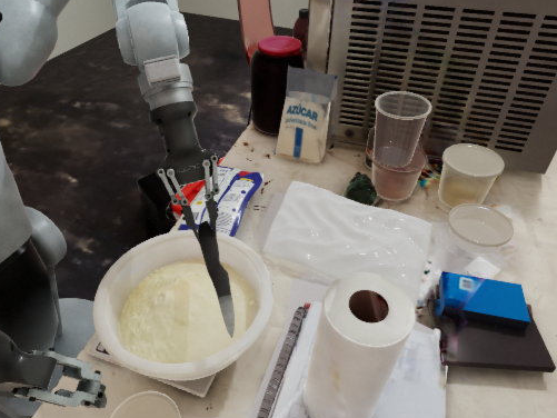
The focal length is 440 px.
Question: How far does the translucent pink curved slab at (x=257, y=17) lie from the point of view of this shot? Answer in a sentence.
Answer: The translucent pink curved slab at (x=257, y=17) has a depth from the camera of 1.943 m.

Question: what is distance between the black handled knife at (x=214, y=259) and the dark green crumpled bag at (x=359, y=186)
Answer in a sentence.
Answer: The segment joining the black handled knife at (x=214, y=259) and the dark green crumpled bag at (x=359, y=186) has a length of 0.465 m.

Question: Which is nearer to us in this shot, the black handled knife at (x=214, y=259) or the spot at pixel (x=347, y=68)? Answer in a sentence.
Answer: Out of the black handled knife at (x=214, y=259) and the spot at pixel (x=347, y=68), closest to the camera is the black handled knife at (x=214, y=259).

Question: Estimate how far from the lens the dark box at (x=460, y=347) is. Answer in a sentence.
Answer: From where the picture was taken, the dark box at (x=460, y=347) is about 0.693 m away.

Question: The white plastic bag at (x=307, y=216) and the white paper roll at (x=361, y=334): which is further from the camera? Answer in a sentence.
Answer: Checking the white plastic bag at (x=307, y=216) against the white paper roll at (x=361, y=334), the farther from the camera turns out to be the white plastic bag.

